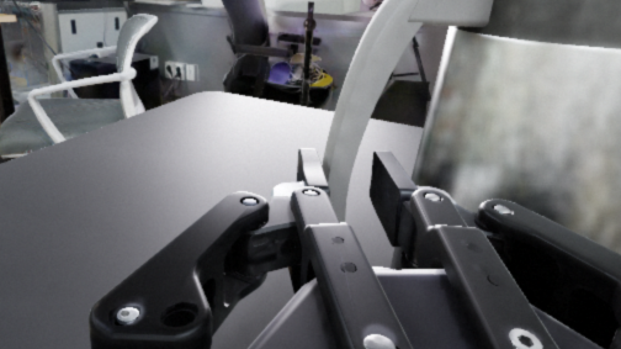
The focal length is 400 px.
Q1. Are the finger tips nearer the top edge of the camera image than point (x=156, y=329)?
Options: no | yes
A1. yes

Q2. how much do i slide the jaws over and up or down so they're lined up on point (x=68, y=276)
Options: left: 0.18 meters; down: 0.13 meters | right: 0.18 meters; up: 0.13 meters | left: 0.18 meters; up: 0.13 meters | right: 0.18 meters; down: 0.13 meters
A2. left: 0.18 meters; down: 0.13 meters

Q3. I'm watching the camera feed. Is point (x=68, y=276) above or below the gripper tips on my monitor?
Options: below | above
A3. below

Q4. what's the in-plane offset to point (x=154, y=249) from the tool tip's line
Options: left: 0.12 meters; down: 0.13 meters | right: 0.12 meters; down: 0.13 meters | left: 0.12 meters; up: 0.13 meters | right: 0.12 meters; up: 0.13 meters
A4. left: 0.12 meters; down: 0.13 meters

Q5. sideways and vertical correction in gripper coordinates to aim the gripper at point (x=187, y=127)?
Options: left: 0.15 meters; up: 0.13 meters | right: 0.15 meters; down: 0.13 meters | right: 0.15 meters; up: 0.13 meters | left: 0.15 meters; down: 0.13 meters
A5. left: 0.15 meters; down: 0.13 meters

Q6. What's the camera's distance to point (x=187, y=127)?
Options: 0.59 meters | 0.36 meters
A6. 0.59 meters

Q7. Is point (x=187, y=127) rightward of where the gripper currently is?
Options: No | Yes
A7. No

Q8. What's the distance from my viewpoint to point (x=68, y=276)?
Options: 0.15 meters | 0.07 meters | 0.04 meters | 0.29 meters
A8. 0.29 meters

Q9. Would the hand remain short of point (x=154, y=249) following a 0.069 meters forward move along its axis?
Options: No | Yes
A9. Yes

